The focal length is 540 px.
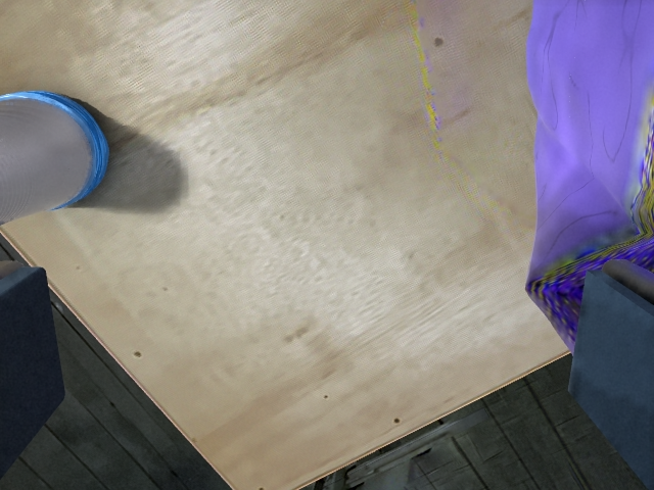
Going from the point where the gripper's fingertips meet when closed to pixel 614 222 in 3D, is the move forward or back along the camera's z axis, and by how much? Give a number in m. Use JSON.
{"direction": "forward", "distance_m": 0.049}

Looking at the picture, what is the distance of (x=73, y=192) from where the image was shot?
302mm

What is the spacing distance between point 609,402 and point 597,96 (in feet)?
0.319

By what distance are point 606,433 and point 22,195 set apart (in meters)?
0.260

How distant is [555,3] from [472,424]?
1249mm

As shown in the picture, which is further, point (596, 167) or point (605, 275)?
point (596, 167)

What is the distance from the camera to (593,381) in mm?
76

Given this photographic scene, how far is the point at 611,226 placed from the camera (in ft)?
0.425

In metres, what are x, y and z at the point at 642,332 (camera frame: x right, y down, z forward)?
(0.038, 0.011, 0.065)

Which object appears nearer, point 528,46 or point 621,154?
point 621,154

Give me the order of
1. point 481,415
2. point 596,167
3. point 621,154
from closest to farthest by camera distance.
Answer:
1. point 621,154
2. point 596,167
3. point 481,415

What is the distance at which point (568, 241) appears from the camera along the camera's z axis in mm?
145

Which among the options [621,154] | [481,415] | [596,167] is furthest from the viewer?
[481,415]

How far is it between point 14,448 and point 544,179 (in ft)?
0.615

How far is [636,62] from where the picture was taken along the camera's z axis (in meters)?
0.116

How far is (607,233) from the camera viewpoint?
129mm

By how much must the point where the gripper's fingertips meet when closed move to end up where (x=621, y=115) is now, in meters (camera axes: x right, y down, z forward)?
(0.069, -0.043, 0.043)

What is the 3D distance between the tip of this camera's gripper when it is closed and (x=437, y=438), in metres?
1.337

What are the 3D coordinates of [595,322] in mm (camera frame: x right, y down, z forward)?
(38, 11, 75)

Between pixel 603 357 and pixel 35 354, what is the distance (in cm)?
7.8

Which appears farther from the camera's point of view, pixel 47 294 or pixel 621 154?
pixel 621 154

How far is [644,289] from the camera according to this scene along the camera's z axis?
0.226ft

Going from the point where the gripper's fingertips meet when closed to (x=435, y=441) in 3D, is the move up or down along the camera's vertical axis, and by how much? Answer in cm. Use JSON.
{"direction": "down", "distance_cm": 46.7}

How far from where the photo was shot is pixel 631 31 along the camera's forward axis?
0.404 ft

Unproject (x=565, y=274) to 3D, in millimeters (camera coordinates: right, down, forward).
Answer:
(63, 8, 143)

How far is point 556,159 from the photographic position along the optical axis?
0.190 m
